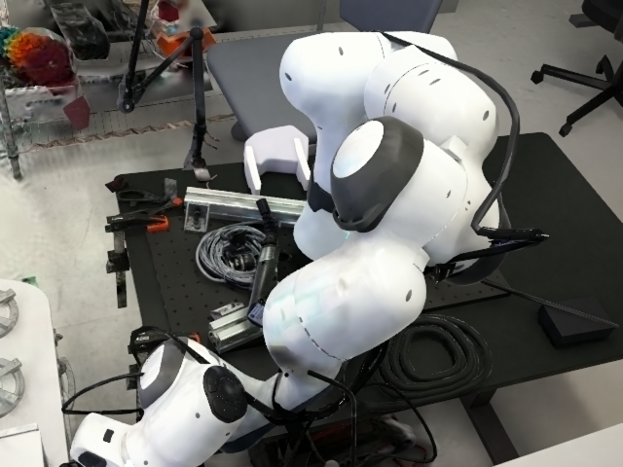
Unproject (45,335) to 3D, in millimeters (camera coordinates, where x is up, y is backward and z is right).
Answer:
(-199, -1385, -521)

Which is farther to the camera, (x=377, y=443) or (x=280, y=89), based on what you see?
(x=280, y=89)

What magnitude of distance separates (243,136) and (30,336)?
1.31 m

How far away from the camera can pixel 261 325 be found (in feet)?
3.55

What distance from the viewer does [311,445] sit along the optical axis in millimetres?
1028

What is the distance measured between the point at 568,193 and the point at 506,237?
0.96 meters

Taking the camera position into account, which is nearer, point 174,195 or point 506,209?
point 174,195

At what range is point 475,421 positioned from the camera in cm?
187.0

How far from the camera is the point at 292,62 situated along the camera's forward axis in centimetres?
93.5

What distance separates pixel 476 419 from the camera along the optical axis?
6.140 feet

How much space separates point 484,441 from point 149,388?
123.8cm

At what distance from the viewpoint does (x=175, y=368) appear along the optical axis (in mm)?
847

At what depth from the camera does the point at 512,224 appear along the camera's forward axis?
1.43 meters

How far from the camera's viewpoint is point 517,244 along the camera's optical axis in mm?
667

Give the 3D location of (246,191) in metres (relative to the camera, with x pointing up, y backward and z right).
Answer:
(0.083, -1.383, -0.126)

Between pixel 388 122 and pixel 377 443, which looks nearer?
pixel 388 122

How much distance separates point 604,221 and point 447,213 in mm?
929
